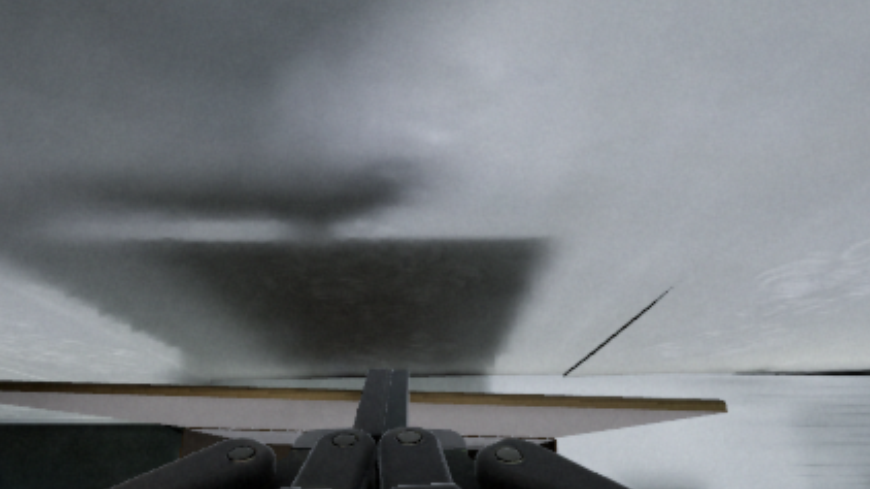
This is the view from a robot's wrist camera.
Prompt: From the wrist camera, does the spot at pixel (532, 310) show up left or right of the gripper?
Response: right

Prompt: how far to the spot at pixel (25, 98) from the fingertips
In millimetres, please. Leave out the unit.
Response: 134

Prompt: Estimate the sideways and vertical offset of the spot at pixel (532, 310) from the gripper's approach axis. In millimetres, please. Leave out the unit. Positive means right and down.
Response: 82, 37

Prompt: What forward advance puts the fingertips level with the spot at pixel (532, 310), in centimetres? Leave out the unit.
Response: 21.7

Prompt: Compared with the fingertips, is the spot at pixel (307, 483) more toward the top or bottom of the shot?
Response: bottom

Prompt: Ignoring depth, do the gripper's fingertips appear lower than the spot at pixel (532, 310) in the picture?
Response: yep

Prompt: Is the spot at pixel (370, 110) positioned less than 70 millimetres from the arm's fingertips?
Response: nope

